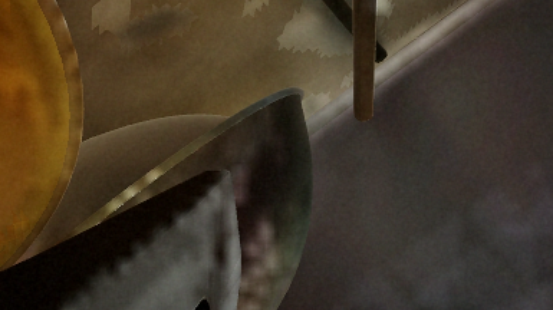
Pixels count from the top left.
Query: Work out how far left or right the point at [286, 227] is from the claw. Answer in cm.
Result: 3.2 centimeters left
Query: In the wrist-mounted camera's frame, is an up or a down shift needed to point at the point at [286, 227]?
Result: down
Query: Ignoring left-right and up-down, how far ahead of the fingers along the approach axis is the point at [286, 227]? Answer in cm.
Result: 10.3 centimeters
